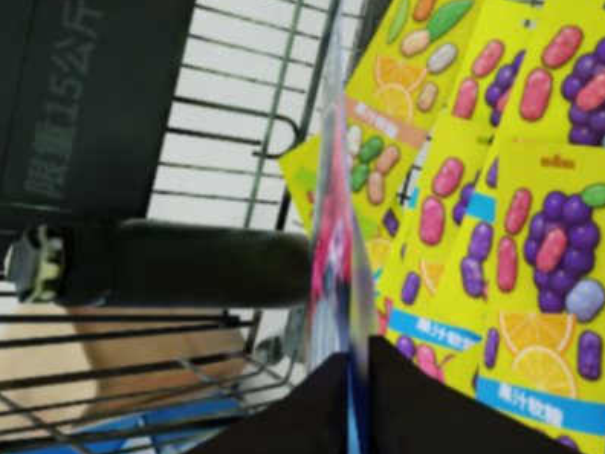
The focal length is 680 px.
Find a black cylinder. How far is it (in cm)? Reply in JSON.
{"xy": [268, 269], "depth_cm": 55.2}
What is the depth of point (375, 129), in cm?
54.1
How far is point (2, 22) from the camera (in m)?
0.468
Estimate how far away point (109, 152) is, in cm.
52.1
